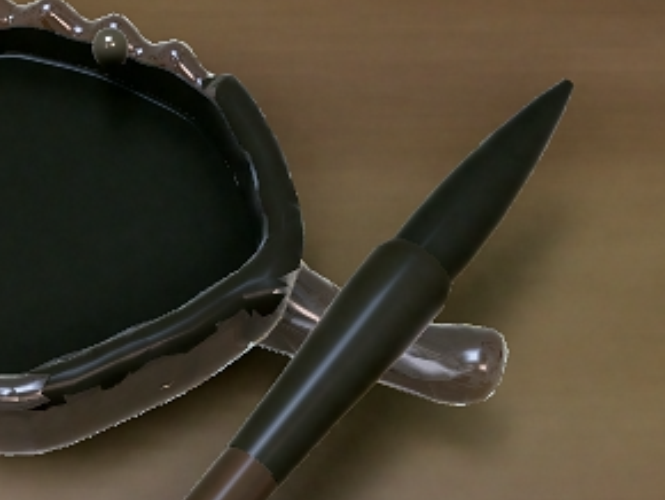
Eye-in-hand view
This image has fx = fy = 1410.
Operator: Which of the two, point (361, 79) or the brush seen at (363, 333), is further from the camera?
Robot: point (361, 79)
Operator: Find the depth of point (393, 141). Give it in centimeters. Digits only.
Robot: 22.5
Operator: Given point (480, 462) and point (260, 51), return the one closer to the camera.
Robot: point (480, 462)
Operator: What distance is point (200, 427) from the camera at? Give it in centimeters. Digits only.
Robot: 19.2
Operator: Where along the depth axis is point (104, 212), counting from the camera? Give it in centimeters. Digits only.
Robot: 19.8
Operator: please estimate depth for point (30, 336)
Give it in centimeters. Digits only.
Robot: 18.5
